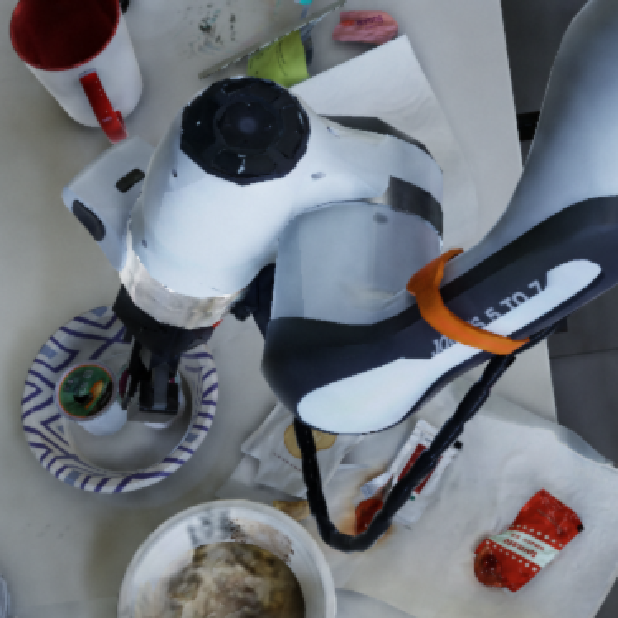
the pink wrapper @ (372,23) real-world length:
0.05 m
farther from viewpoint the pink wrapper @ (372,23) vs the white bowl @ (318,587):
The pink wrapper
